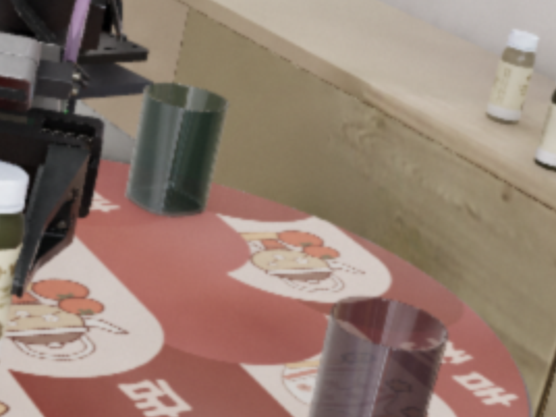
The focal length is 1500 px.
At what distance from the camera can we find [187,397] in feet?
3.025

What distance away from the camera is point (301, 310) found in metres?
1.077

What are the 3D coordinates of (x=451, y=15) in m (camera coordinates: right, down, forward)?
(0.252, -0.281, 2.171)

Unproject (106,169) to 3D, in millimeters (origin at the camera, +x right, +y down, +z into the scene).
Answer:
(-142, -33, 1269)

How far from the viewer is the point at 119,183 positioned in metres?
1.243

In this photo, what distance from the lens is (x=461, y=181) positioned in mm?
1601

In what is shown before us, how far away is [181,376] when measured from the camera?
94.6 centimetres

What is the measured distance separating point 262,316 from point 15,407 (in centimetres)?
23.0

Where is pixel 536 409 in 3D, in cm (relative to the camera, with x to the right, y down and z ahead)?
(25.9, 20.2, 151.1)

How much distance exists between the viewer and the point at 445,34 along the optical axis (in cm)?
215.6

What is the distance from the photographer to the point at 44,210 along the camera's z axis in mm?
777

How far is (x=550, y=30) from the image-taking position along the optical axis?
2005mm

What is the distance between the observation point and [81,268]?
1069mm
